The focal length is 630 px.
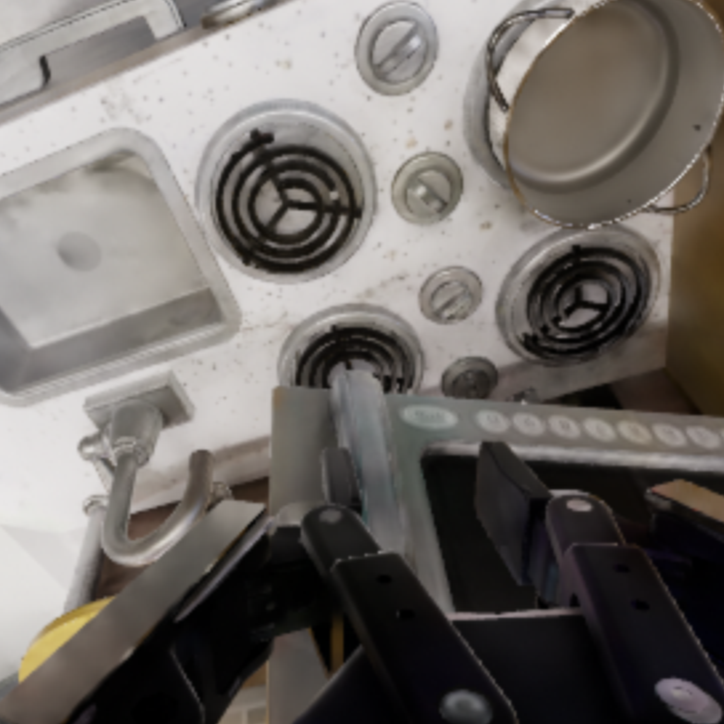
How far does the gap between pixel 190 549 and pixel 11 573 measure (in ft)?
5.910

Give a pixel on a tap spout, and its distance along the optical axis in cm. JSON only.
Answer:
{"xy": [195, 496], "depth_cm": 42.9}

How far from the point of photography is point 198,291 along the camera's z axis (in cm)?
59.3

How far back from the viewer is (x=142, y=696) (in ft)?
0.240

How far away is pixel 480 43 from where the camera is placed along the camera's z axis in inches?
17.59

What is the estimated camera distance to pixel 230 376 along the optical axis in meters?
0.573

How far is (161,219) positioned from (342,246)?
17.3 cm

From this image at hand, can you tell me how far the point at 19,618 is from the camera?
1668mm

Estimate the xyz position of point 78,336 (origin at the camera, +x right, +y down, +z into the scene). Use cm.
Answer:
(-28.3, -2.0, 59.8)

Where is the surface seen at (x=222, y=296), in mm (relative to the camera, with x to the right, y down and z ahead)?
(-122, -49, 524)

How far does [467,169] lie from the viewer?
49.2 cm

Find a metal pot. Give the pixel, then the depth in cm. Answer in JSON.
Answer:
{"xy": [658, 75], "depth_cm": 45.2}

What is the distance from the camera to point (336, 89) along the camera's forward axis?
17.71 inches

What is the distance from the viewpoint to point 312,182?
47.6 cm

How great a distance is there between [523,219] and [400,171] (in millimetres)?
108
